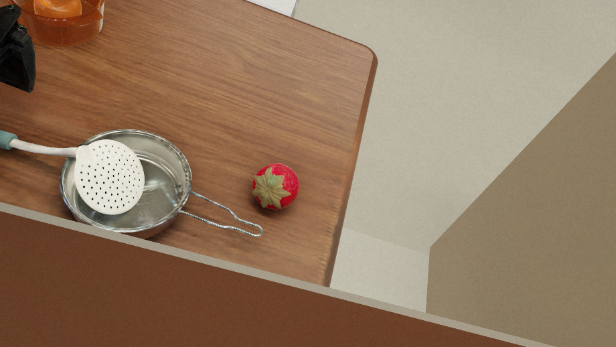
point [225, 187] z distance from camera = 48.1 cm
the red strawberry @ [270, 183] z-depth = 45.3 cm
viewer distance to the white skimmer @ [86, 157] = 41.7 cm
